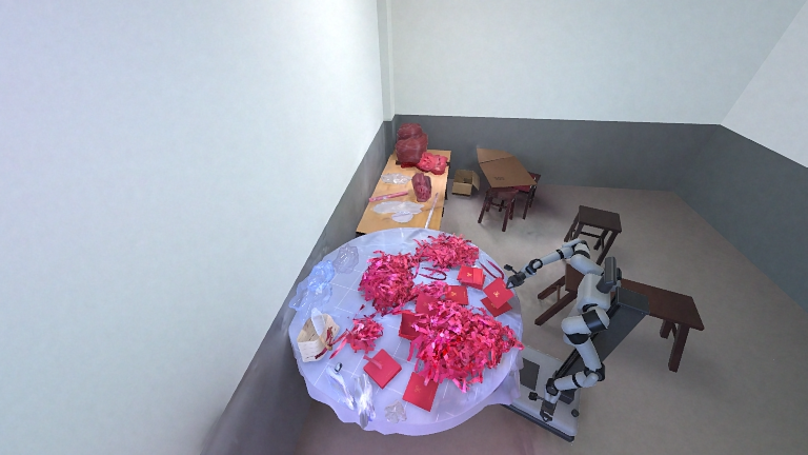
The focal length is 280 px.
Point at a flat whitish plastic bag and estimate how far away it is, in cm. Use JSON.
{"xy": [400, 216], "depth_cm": 302.8}
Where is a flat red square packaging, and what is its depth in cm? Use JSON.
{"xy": [412, 393], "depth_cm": 138.5}
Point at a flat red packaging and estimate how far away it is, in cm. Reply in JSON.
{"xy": [499, 290], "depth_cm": 172.6}
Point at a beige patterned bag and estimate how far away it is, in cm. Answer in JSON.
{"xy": [307, 345], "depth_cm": 145.6}
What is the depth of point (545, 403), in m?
1.628
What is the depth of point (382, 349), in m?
1.543
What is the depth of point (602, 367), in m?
1.367
